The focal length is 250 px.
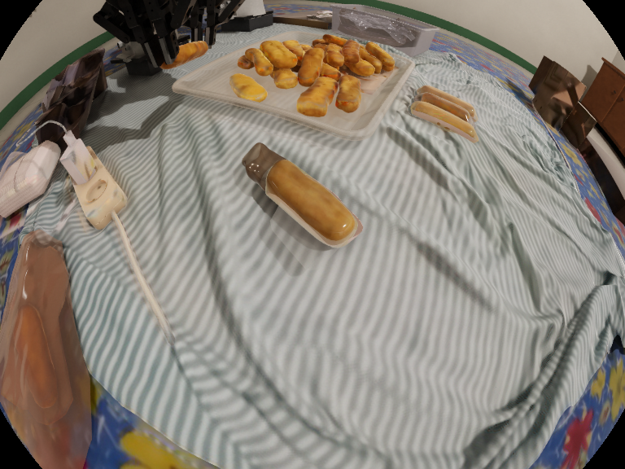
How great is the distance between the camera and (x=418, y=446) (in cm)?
13.4

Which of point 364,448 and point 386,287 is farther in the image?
point 386,287

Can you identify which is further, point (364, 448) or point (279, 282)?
point (279, 282)

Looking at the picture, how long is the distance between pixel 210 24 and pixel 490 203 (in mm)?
487

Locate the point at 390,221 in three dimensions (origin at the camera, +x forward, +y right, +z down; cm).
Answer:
(24.4, 8.0, -1.4)

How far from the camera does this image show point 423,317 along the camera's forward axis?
202 millimetres

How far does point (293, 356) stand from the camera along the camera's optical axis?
0.574ft

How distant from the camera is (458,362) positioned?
178mm

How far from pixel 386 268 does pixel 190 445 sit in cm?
22.9

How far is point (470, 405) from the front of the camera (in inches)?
5.84

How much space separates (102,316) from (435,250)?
0.333 meters

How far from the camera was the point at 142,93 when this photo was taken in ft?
1.301

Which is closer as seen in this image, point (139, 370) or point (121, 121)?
point (139, 370)

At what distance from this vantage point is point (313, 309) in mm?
199

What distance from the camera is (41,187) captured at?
0.740ft

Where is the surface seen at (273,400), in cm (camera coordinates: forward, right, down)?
(14.8, -2.8, 11.9)

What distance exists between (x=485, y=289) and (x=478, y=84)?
64.9cm

